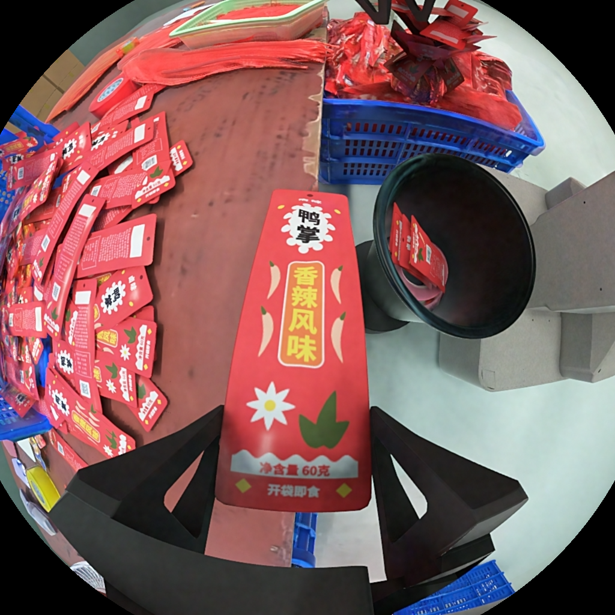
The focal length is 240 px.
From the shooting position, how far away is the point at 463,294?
40.7 cm

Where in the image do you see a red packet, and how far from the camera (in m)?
(294, 430), 0.091 m

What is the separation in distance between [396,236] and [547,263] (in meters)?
0.320

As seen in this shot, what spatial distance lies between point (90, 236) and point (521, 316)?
0.784m

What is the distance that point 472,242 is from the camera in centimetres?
37.2

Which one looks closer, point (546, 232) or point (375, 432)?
point (375, 432)

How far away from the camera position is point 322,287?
137 millimetres

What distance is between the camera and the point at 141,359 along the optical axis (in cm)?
24.1

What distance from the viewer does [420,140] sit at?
44.8cm

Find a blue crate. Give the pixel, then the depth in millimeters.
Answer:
[333, 170], 625 millimeters

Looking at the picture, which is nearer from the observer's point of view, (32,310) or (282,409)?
(282,409)

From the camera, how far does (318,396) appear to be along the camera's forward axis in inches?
3.97

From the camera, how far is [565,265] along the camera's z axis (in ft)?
0.769

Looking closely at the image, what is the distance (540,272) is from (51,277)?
89.1 cm

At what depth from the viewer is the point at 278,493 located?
0.266 feet

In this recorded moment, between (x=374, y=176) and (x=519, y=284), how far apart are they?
542 mm

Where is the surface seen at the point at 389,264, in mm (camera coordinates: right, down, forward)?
(88, -46, 249)

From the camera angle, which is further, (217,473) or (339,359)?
(339,359)

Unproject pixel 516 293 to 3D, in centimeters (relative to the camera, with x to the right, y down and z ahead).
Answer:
(28.9, -2.0, 24.9)
